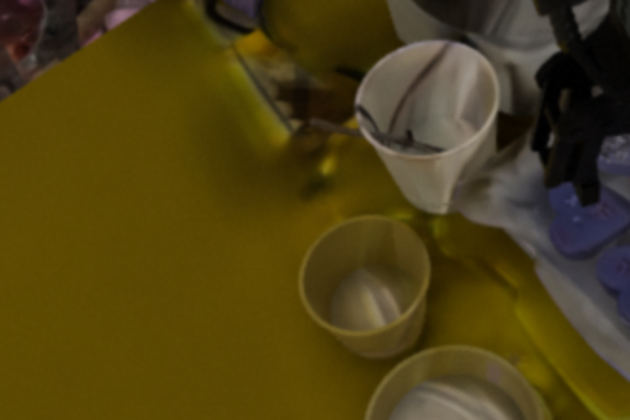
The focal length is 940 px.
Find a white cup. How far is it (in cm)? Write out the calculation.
Pixel: (447, 91)
Endpoints: (369, 69), (487, 160)
Apparent span = sqrt((487 - 369)^2 + (160 - 69)^2) = 149 px
True span ≈ 6.7 cm
Depth = focal length * true span / apparent span = 940 * 6.7 / 149 = 42.3 cm
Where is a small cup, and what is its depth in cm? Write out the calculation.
Pixel: (362, 271)
Endpoints: (322, 234), (420, 332)
Apparent span = sqrt((420 - 322)^2 + (332 - 234)^2) = 139 px
True span ≈ 6.0 cm
Depth = focal length * true span / apparent span = 940 * 6.0 / 139 = 40.6 cm
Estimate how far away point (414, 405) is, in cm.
37.5
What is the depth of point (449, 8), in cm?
43.2
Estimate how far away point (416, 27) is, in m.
0.480
